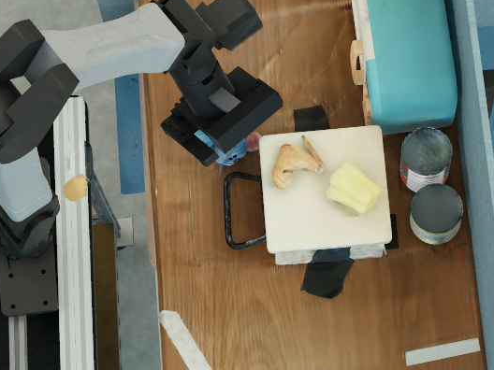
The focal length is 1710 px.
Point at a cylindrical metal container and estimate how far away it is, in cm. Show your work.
Position in the image: (428, 158)
Endpoints: (401, 157), (450, 162)
Apparent span = √((450 - 401)² + (162 - 157)²) = 49 px
Physical span ≈ 6.1 cm
Depth = focal length · physical span / apparent span = 1710 · 6.1 / 49 = 212.9 cm
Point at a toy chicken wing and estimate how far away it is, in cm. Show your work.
Position in the image: (312, 161)
Endpoints: (271, 172), (317, 152)
Apparent span = √((317 - 271)² + (172 - 152)²) = 50 px
Physical span ≈ 6.2 cm
Depth = focal length · physical span / apparent span = 1710 · 6.2 / 50 = 212.0 cm
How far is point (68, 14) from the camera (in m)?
2.970
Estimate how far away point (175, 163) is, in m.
2.183
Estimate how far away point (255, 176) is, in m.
2.133
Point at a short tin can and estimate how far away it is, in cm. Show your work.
Position in the image: (443, 220)
Endpoints: (436, 183), (436, 244)
Apparent span = 244 - 183 = 61 px
Physical span ≈ 8.0 cm
Depth = focal length · physical span / apparent span = 1710 · 8.0 / 61 = 224.3 cm
